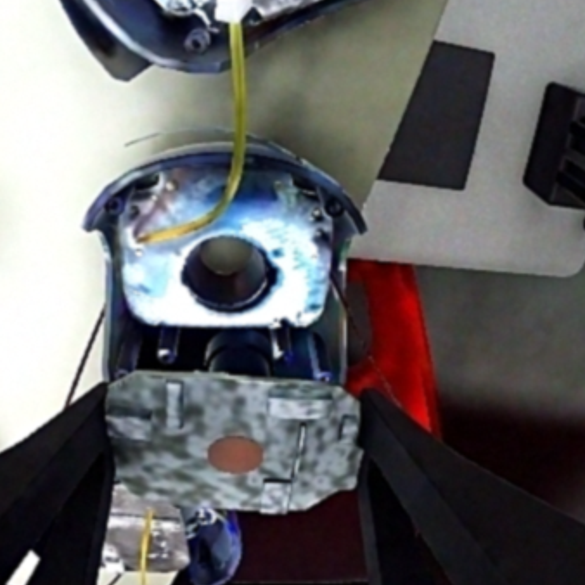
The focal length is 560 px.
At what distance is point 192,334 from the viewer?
179mm

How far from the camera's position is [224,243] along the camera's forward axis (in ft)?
0.58

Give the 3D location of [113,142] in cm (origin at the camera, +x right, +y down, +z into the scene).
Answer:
(-5.3, -4.3, 15.5)

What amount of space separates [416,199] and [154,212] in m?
0.67

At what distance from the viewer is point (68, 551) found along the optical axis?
0.293 ft

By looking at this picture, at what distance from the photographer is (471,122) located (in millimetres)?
717

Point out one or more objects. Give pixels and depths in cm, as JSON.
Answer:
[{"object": "black housing", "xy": [175, 296], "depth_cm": 16.2}]

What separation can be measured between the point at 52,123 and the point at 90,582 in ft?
0.41

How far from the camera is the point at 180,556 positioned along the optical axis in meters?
0.20

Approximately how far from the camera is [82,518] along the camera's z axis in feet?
0.31

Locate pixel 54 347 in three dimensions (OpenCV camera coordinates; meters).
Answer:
(-0.086, 0.022, 0.192)

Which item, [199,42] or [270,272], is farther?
[270,272]

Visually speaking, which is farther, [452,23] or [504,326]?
[504,326]

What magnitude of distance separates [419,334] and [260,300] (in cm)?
67.2

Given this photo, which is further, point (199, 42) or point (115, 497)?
point (115, 497)

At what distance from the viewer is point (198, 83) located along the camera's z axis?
0.489ft

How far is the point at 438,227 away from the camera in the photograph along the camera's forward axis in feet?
2.63

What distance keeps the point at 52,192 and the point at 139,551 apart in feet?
0.46
